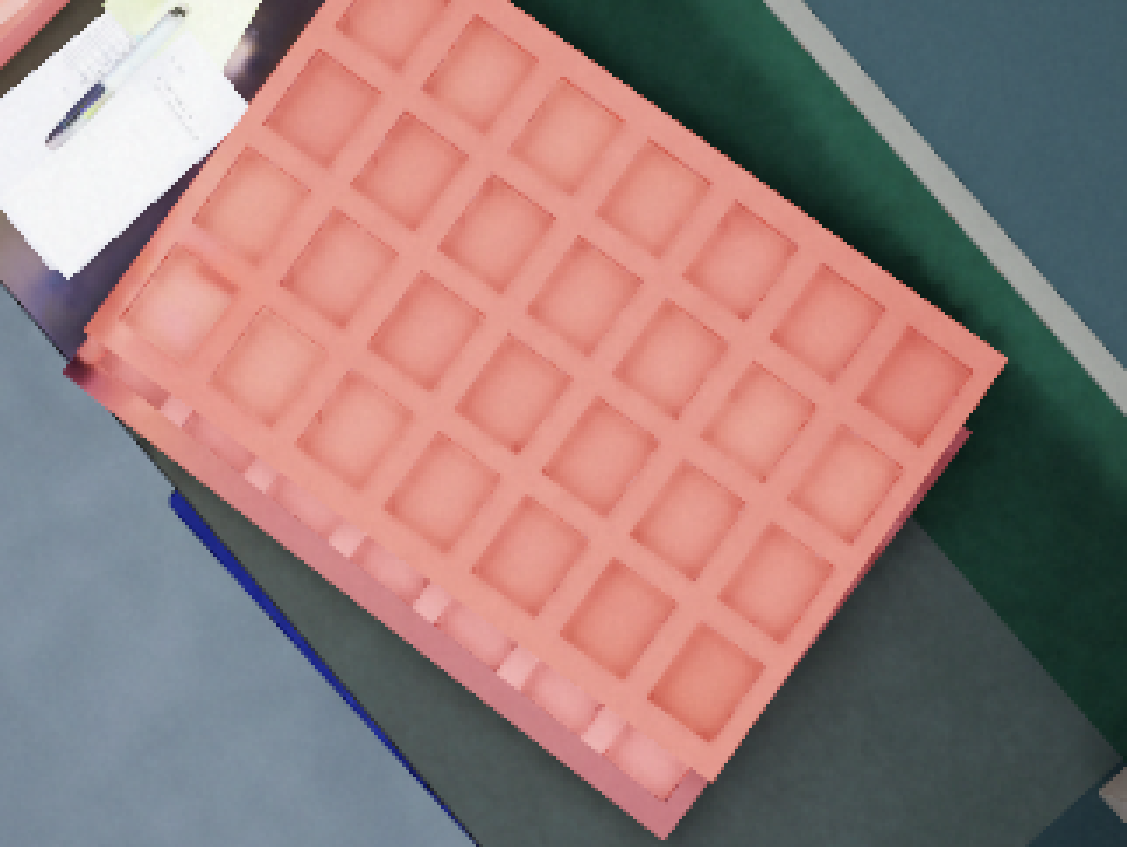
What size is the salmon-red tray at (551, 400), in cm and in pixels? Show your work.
Actual size ~ 54.2 cm
Edges: (234, 122), (859, 570)
Apparent size = sqrt((859 - 234)**2 + (570 - 122)**2) = 769 px
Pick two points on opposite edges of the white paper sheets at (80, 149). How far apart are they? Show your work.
Actual size ~ 18.6 cm
Edges: (5, 213), (202, 49)
Apparent size = sqrt((202 - 5)**2 + (213 - 49)**2) = 256 px
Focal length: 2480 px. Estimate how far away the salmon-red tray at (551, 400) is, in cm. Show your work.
Distance from the camera = focal length * actual size / apparent size = 2480 * 54.2 / 769 = 174.8 cm
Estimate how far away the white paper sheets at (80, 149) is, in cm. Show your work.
Distance from the camera = focal length * actual size / apparent size = 2480 * 18.6 / 256 = 180.2 cm
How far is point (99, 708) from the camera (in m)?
2.547
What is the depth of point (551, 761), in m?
1.785
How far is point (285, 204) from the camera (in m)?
1.762
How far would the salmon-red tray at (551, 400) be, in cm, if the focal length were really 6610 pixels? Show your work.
Distance from the camera = focal length * actual size / apparent size = 6610 * 54.2 / 769 = 465.9 cm
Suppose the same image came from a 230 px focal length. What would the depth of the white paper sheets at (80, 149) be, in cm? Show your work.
Distance from the camera = focal length * actual size / apparent size = 230 * 18.6 / 256 = 16.7 cm
